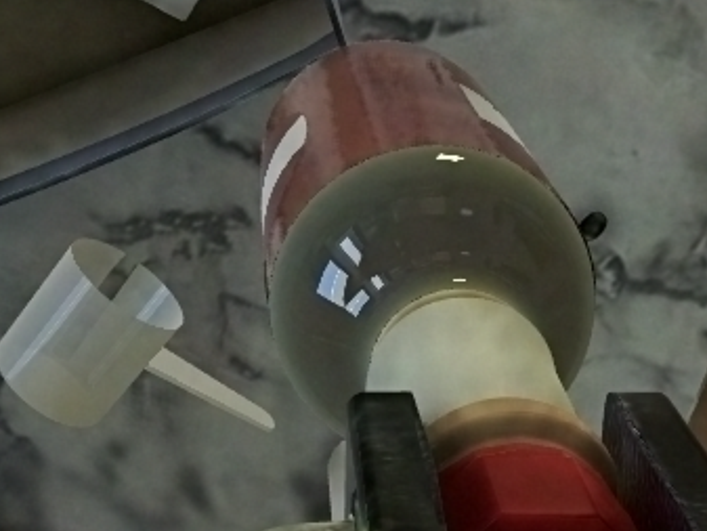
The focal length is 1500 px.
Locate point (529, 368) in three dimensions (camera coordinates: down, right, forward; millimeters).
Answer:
(12, 21, 177)

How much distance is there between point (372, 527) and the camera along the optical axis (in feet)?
0.441

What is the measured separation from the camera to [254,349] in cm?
53.8

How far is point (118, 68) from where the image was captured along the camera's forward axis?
0.491 m

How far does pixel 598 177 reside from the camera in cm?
52.3

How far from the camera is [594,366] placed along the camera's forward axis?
54.7 centimetres

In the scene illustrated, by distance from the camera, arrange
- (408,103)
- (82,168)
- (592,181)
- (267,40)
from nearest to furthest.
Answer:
(408,103) → (82,168) → (267,40) → (592,181)

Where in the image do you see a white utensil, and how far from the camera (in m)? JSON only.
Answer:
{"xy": [87, 364], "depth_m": 0.489}

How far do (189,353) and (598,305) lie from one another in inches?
5.82

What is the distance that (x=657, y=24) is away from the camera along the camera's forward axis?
50.6cm

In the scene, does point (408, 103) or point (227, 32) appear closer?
point (408, 103)

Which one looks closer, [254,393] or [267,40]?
[267,40]

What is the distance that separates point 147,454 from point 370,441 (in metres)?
0.409

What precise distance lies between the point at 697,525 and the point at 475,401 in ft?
0.110

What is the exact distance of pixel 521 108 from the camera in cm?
51.3

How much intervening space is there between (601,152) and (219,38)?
141mm

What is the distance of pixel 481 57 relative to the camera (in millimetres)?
507

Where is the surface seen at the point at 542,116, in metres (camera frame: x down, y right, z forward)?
(-0.051, 0.065, 0.515)
